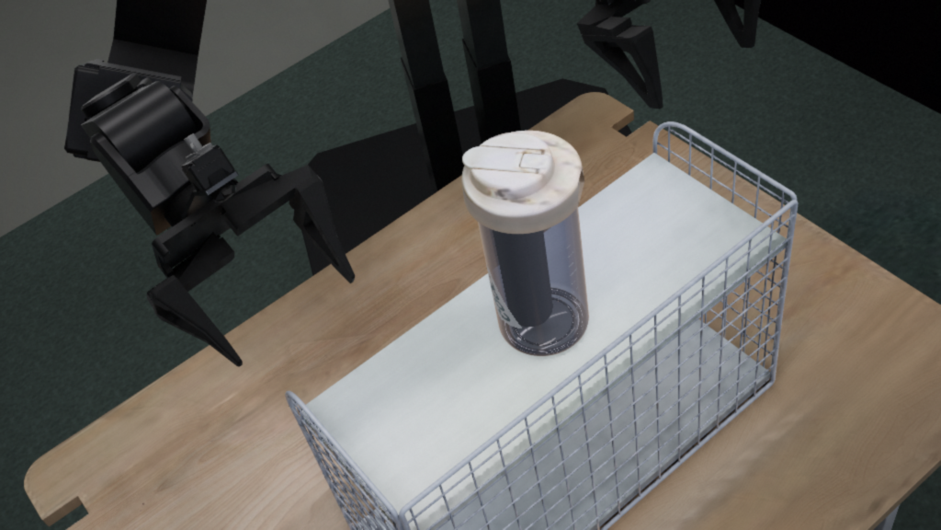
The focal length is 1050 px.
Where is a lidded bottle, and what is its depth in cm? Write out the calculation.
Position in the image: (516, 189)
Edges: (482, 245), (581, 241)
Apparent size = sqrt((581 - 482)^2 + (245 - 241)^2) = 99 px
True size ≈ 7.0 cm
Depth = focal length * true size / apparent size = 1050 * 7.0 / 99 = 74.2 cm
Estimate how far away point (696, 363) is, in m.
1.020
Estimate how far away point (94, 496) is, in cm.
103.8
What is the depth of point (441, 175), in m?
1.603
